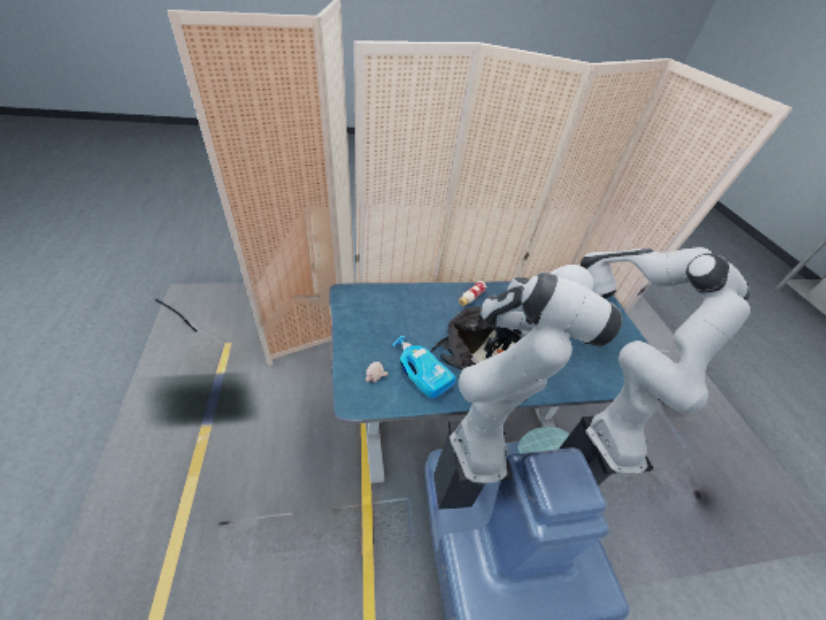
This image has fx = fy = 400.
Please, the length of the blue pump detergent bottle near (441, 377)? Roughly is fine.
Answer: 0.2 meters
I'm wondering whether the blue pump detergent bottle near (441, 377) is less wide than 0.074 meters. (Y/N)
Answer: N
Can you tell how far the folding screen near (279, 108) is from the camera? Roughly is fine.
Answer: 1.6 meters
